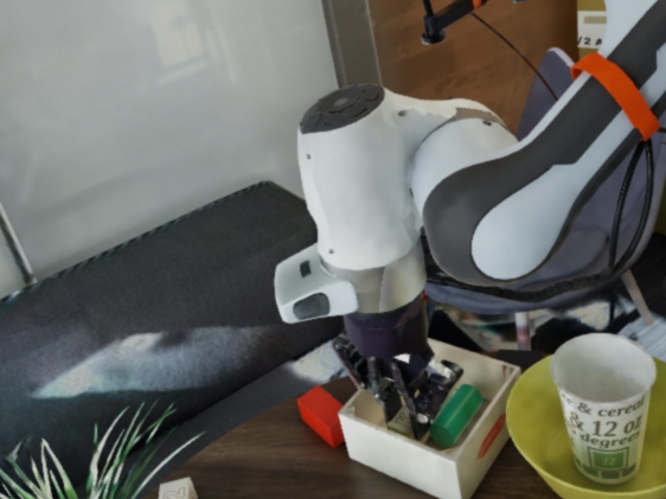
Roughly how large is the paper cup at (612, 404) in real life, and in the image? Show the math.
Real size ~ 13.0 cm
Edge pixels: (593, 333), (632, 476)
Apparent size = sqrt((632 - 593)**2 + (476 - 333)**2) = 148 px
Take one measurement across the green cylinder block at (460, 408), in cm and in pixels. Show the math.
Real size ~ 6.6 cm
Edge pixels: (437, 441), (475, 388)
Apparent size = sqrt((475 - 437)**2 + (441 - 388)**2) = 65 px
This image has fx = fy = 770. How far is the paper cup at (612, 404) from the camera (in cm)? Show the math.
Distance from the camera = focal length * real size / apparent size = 770 * 13.0 / 148 = 67.6 cm
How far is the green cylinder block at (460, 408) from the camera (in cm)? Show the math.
Distance from the camera = focal length * real size / apparent size = 770 * 6.6 / 65 = 78.2 cm
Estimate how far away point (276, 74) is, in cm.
210.4
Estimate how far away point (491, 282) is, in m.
0.543
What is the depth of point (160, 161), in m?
1.972
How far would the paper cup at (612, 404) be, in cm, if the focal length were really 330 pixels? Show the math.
Distance from the camera = focal length * real size / apparent size = 330 * 13.0 / 148 = 29.0 cm
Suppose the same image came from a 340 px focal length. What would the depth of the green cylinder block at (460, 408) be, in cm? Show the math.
Distance from the camera = focal length * real size / apparent size = 340 * 6.6 / 65 = 34.5 cm
